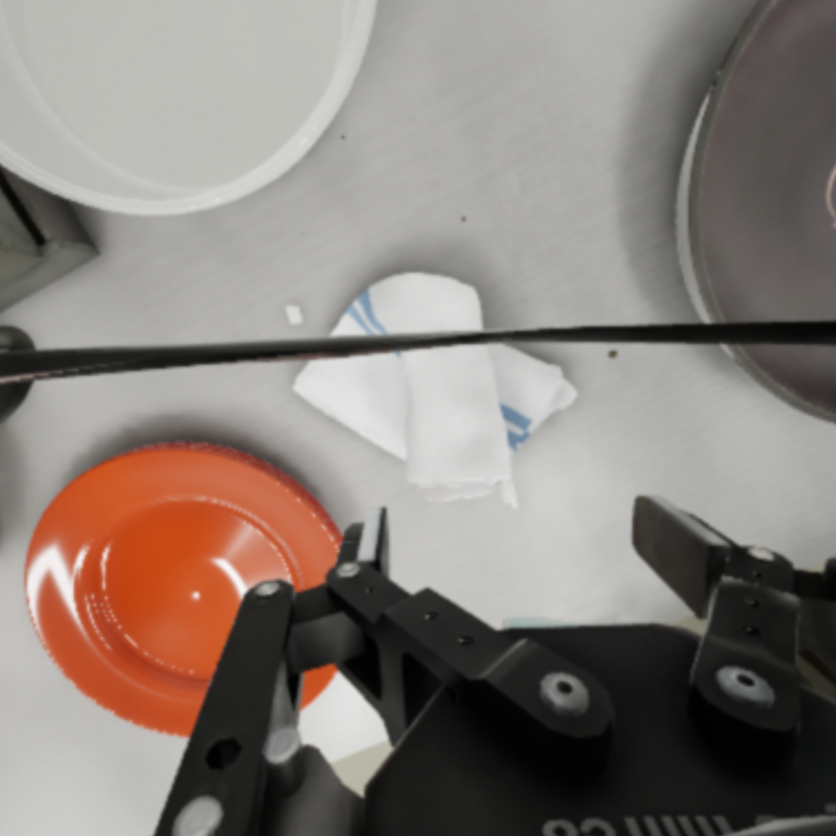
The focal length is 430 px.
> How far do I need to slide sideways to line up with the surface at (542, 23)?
right: 2.1 in
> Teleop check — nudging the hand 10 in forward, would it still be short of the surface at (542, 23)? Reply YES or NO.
NO
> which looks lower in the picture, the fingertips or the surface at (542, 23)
the fingertips
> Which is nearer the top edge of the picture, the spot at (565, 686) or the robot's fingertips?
the robot's fingertips
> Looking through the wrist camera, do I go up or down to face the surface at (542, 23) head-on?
up
